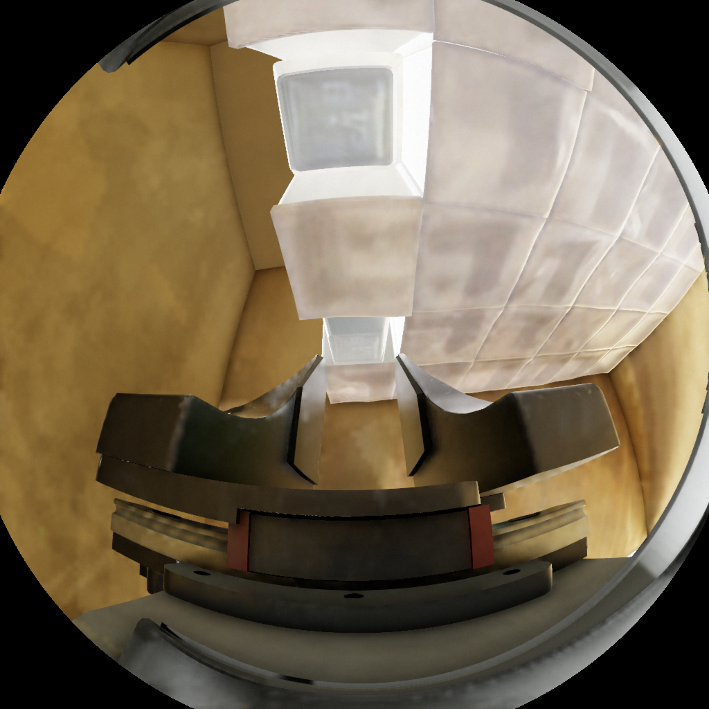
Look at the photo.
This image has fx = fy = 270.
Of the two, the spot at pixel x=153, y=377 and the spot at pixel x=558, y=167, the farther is the spot at pixel x=153, y=377.
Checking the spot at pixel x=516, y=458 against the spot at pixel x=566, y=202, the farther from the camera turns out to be the spot at pixel x=566, y=202.
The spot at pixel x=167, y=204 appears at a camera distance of 120 millimeters.
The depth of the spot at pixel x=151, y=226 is 110 millimeters.
